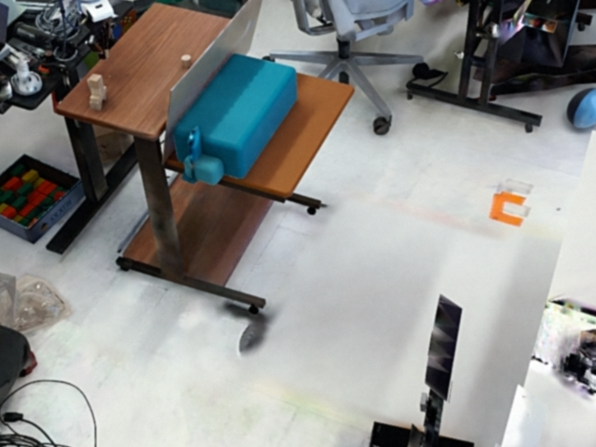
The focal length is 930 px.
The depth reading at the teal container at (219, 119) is 2.7 m.
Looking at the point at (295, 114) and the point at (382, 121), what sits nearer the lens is the point at (295, 114).
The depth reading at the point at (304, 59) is 3.9 m.
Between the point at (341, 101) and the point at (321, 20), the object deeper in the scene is the point at (321, 20).
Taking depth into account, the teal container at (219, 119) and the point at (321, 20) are 1.0 m apart.
